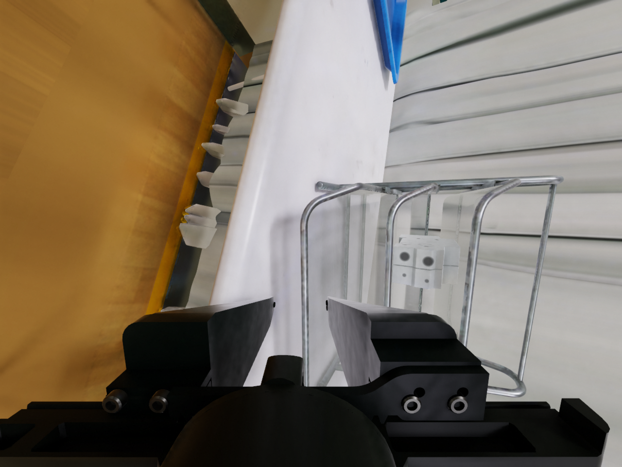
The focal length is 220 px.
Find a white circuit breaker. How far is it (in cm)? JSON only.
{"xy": [433, 270], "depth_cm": 17.7}
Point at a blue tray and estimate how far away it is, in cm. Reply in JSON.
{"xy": [390, 40], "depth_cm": 41.4}
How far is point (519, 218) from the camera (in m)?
0.448
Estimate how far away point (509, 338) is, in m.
0.426
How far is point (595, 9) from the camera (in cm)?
46.8
